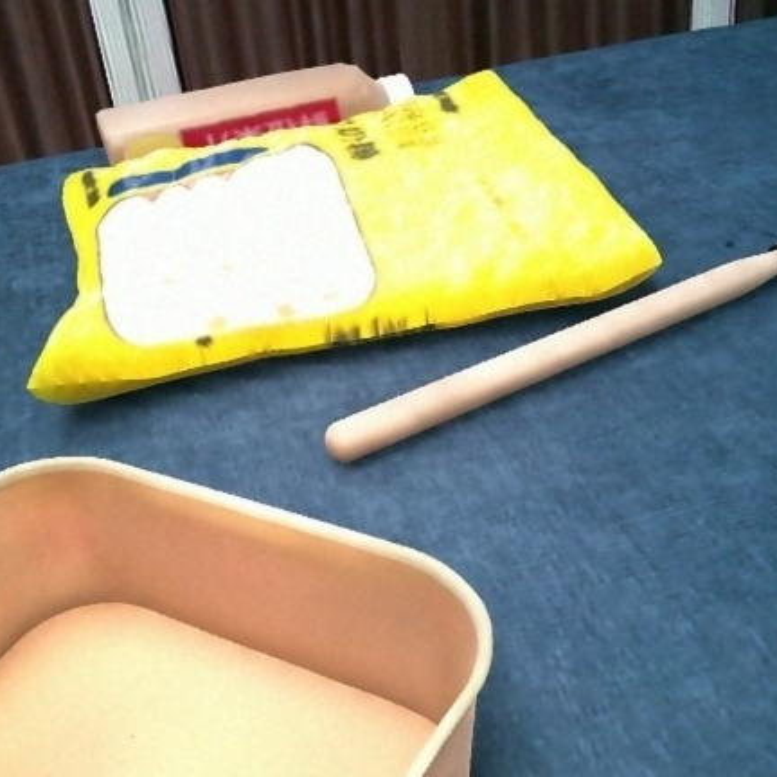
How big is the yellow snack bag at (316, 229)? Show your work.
True span: about 22.2 cm
Edges: (77, 277), (595, 174)
Span in pixels = sqrt((595 - 77)^2 + (277 - 174)^2) = 528 px
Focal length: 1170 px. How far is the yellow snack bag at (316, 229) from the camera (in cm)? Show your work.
Distance from the camera = focal length * true span / span in pixels = 1170 * 22.2 / 528 = 49.2 cm
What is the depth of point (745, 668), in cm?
32.3
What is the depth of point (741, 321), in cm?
47.0
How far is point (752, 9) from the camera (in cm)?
107.4
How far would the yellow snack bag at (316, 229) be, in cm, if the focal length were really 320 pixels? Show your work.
Distance from the camera = focal length * true span / span in pixels = 320 * 22.2 / 528 = 13.5 cm
